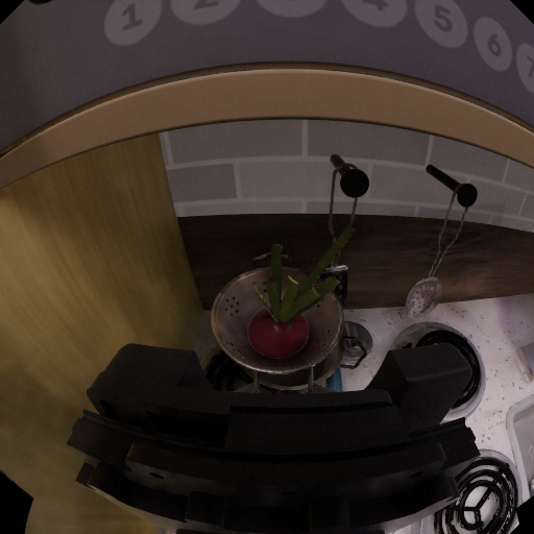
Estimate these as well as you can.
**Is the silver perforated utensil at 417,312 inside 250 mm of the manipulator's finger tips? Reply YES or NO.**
YES.

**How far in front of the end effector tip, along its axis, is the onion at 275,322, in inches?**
Around 1.7 in.

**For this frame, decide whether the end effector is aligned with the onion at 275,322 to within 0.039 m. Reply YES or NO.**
YES.

